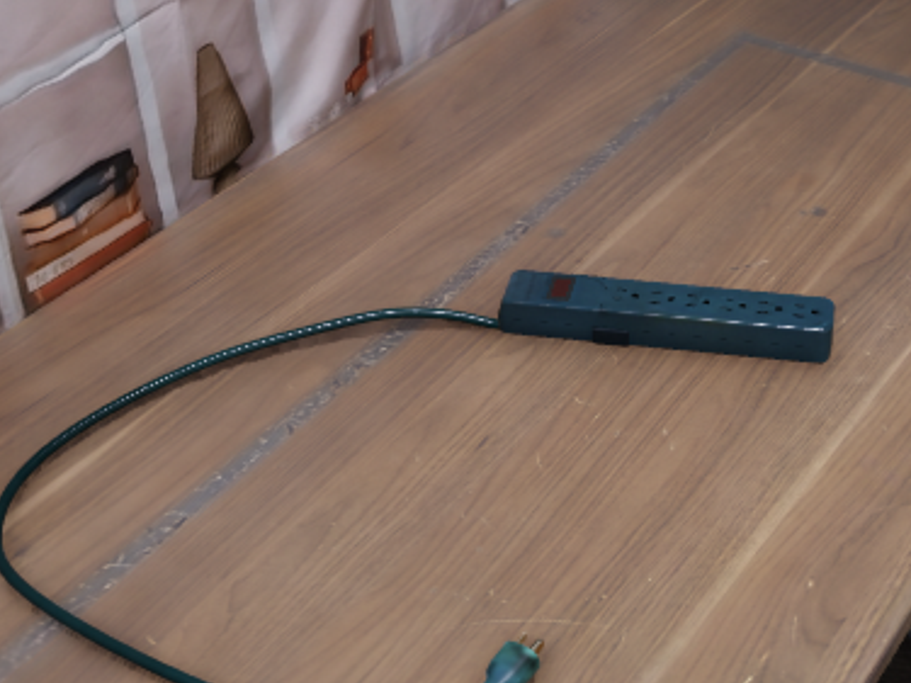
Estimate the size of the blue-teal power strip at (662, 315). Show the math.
True size: about 26.2 cm
Endpoints: (500, 300), (833, 332)
Apparent size = sqrt((833 - 500)^2 + (332 - 300)^2) = 335 px
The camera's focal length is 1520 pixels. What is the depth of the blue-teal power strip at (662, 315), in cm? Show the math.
Distance = focal length * true size / apparent size = 1520 * 26.2 / 335 = 118.9 cm
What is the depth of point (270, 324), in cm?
122.4
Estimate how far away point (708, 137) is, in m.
1.468
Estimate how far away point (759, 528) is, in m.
1.045
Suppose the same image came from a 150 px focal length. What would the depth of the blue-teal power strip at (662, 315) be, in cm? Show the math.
Distance = focal length * true size / apparent size = 150 * 26.2 / 335 = 11.7 cm
